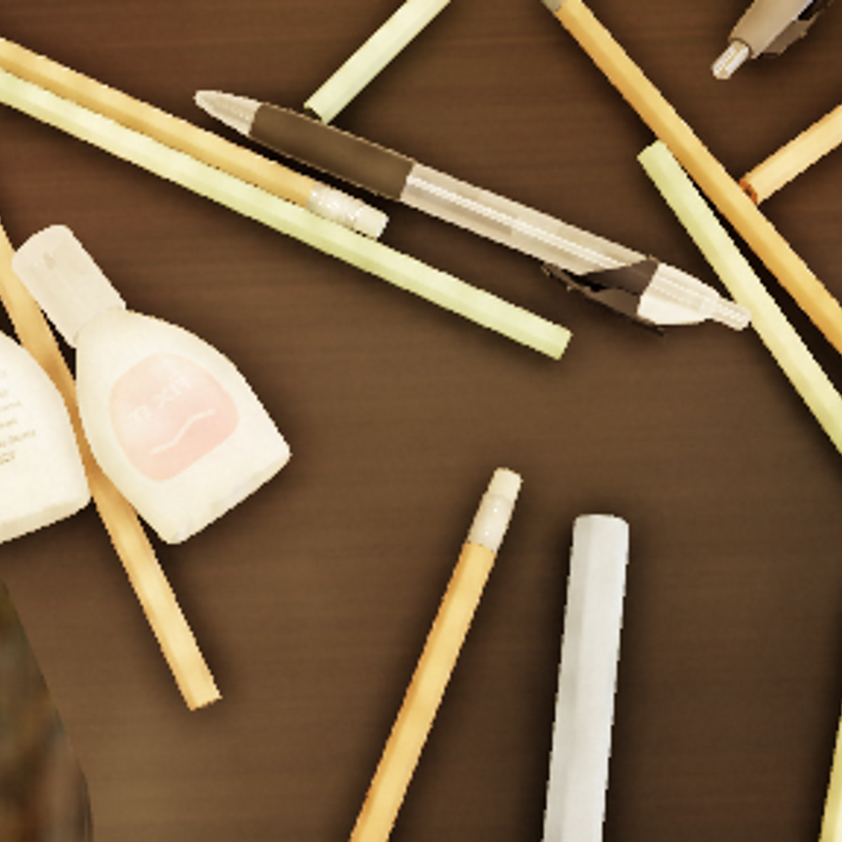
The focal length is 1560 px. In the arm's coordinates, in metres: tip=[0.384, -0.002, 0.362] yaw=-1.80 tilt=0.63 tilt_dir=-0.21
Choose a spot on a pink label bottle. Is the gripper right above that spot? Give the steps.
Pink label bottle: at (176, 475)
Going straight down, the gripper lands at: (301, 831)
Error right in the picture ≈ -0.027 m
Error up in the picture ≈ 0.078 m
Picture right, in the arm's axes = (cos(yaw), sin(yaw)) = (cos(-1.80), sin(-1.80)) = (-0.227, -0.974)
Picture up, in the arm's axes = (-sin(yaw), cos(yaw)) = (0.974, -0.227)
Move = error right * picture right + error up * picture up = -0.027 * (-0.227, -0.974) + 0.078 * (0.974, -0.227) = (0.082, 0.009) m
New position = tip + move = (0.384, -0.002) + (0.082, 0.009) = (0.466, 0.007) m
Length of the move = sqrt(0.082^2 + 0.009^2) = 0.082 m
Lined up (within 0.02 m)? 0.082 >= 0.02, so no
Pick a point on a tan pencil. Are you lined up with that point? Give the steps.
Tan pencil: at (159, 609)
Going straight down, the gripper lands at: (301, 831)
Error right in the picture ≈ -0.032 m
Error up in the picture ≈ 0.049 m
Picture right, in the arm's axes = (cos(yaw), sin(yaw)) = (cos(-1.80), sin(-1.80)) = (-0.227, -0.974)
Picture up, in the arm's axes = (-sin(yaw), cos(yaw)) = (0.974, -0.227)
Move = error right * picture right + error up * picture up = -0.032 * (-0.227, -0.974) + 0.049 * (0.974, -0.227) = (0.055, 0.020) m
New position = tip + move = (0.384, -0.002) + (0.055, 0.020) = (0.439, 0.018) m
Length of the move = sqrt(0.055^2 + 0.020^2) = 0.059 m
Lined up (within 0.02 m)? 0.059 >= 0.02, so no
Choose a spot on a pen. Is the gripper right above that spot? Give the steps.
Pen: at (630, 276)
Going straight down, the gripper lands at: (301, 831)
Error right in the picture ≈ 0.079 m
Error up in the picture ≈ 0.128 m
Picture right, in the arm's axes = (cos(yaw), sin(yaw)) = (cos(-1.80), sin(-1.80)) = (-0.227, -0.974)
Picture up, in the arm's axes = (-sin(yaw), cos(yaw)) = (0.974, -0.227)
Move = error right * picture right + error up * picture up = 0.079 * (-0.227, -0.974) + 0.128 * (0.974, -0.227) = (0.107, -0.106) m
New position = tip + move = (0.384, -0.002) + (0.107, -0.106) = (0.491, -0.108) m
Length of the move = sqrt(0.107^2 + (-0.106)^2) = 0.151 m
Lined up (within 0.02 m)? 0.151 >= 0.02, so no
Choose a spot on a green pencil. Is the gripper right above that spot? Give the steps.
Green pencil: at (670, 176)
Going straight down, the gripper lands at: (301, 831)
Error right in the picture ≈ 0.092 m
Error up in the picture ≈ 0.155 m
Picture right, in the arm's axes = (cos(yaw), sin(yaw)) = (cos(-1.80), sin(-1.80)) = (-0.227, -0.974)
Picture up, in the arm's axes = (-sin(yaw), cos(yaw)) = (0.974, -0.227)
Move = error right * picture right + error up * picture up = 0.092 * (-0.227, -0.974) + 0.155 * (0.974, -0.227) = (0.130, -0.125) m
New position = tip + move = (0.384, -0.002) + (0.130, -0.125) = (0.514, -0.127) m
Length of the move = sqrt(0.130^2 + (-0.125)^2) = 0.180 m
Lined up (within 0.02 m)? 0.180 >= 0.02, so no
